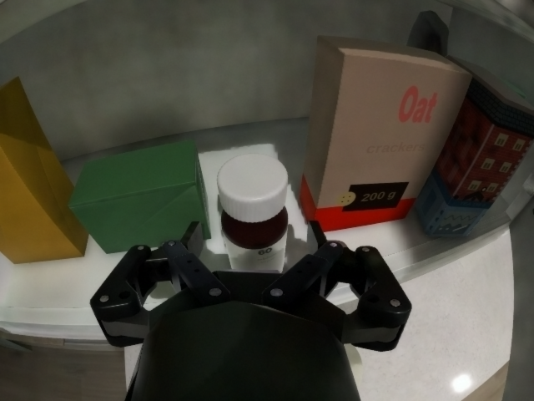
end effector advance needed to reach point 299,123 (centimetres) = 23.5
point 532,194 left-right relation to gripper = right
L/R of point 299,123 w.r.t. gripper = right
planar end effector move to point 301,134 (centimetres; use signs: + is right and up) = (+6.2, +6.0)
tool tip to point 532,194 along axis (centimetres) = 2.8
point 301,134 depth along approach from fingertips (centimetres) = 20.7
